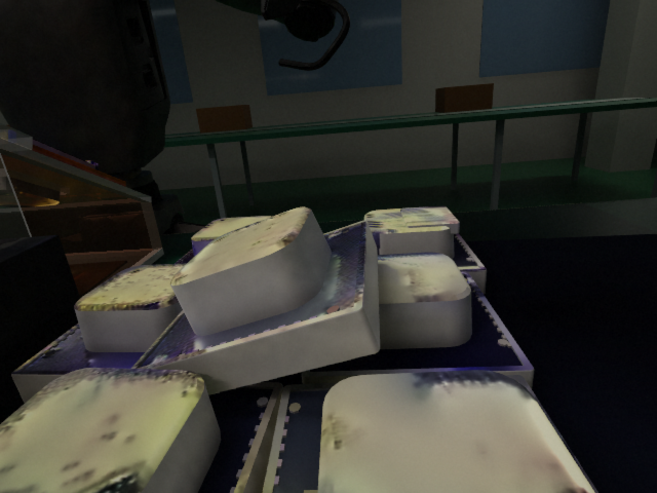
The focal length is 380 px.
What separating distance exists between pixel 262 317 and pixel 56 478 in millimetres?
66

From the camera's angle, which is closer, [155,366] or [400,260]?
[155,366]

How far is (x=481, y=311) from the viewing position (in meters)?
0.180

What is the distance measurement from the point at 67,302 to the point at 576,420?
0.280m

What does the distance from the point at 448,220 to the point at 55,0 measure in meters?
0.462

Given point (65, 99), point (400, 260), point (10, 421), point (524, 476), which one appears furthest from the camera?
point (65, 99)

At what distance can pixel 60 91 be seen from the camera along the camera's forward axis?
0.447 meters

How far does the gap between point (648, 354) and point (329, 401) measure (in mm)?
152

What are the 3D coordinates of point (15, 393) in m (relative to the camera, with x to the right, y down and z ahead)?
(-0.166, 0.078, 0.201)

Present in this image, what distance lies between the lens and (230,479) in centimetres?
10.9

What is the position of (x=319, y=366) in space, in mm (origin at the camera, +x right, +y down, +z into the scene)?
(-3, 38, 119)

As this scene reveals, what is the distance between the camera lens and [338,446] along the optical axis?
90mm

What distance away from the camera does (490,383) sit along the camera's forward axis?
0.342 ft

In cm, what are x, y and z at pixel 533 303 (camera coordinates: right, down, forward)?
(11.5, 3.2, 21.2)

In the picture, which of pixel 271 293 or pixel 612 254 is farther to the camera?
pixel 612 254

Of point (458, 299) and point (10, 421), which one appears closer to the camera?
point (10, 421)

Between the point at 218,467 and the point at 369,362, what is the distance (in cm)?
6.6

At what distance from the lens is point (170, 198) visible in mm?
607

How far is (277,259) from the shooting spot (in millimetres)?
125

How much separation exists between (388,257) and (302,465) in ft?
0.357

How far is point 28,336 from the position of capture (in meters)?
0.212

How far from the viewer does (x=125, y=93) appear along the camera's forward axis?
46.4 cm

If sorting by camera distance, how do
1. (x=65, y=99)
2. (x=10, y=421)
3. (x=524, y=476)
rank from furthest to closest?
(x=65, y=99)
(x=10, y=421)
(x=524, y=476)
